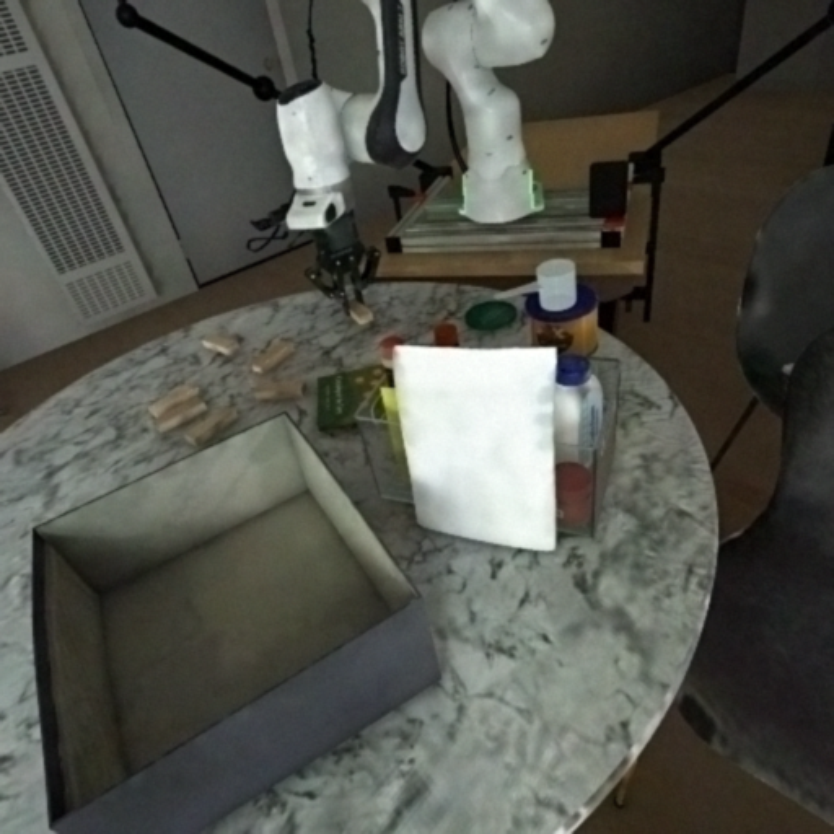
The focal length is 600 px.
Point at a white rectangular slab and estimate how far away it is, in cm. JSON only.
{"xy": [489, 396], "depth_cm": 50.8}
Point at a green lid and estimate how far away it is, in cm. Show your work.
Pixel: (482, 318)
Edge pixels: (464, 316), (516, 316)
Apparent size = 516 - 464 = 52 px
Actual size: about 8.7 cm
Distance from the camera = focal length * actual size / apparent size = 600 * 8.7 / 52 = 100.4 cm
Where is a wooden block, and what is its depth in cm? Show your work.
Pixel: (272, 393)
Edge pixels: (254, 392), (305, 388)
Apparent size = sqrt((305 - 254)^2 + (392 - 388)^2) = 51 px
Actual size: about 8.0 cm
Distance from the camera = focal length * actual size / apparent size = 600 * 8.0 / 51 = 94.1 cm
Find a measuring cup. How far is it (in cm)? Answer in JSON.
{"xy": [562, 284], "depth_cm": 70.2}
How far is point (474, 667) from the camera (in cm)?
52.0
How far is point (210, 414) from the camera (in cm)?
90.4
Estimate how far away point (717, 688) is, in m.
0.75
